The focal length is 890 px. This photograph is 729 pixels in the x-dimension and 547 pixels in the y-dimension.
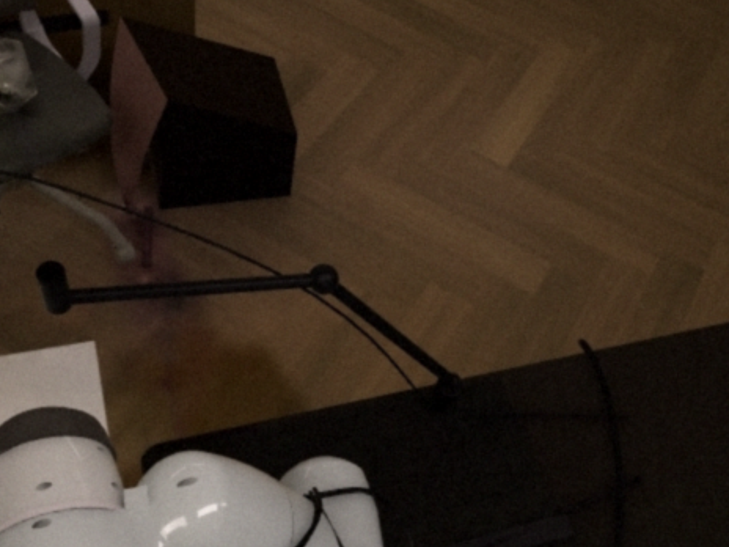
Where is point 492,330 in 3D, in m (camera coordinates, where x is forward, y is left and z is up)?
(2.540, -0.368, -0.165)

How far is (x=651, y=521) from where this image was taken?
1.394 meters

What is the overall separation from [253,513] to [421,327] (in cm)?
184.7

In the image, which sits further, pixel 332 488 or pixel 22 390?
pixel 22 390

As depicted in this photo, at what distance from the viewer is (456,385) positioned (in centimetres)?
139.8

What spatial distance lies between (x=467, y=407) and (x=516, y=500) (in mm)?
170

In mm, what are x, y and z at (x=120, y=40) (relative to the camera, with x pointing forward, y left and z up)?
(2334, 638, 609)

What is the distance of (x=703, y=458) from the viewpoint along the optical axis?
1.474 m

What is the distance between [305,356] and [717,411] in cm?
116.3

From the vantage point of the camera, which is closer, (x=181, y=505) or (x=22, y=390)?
(x=181, y=505)

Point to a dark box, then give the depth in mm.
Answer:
(234, 113), 2377 mm

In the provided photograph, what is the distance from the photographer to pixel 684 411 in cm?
152.3

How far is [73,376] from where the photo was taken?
1470 mm

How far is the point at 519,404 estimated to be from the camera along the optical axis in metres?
1.485

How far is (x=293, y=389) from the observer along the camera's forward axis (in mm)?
2336

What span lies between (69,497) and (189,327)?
1.789 m

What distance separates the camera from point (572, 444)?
145.5 centimetres

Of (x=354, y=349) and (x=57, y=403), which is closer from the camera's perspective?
(x=57, y=403)
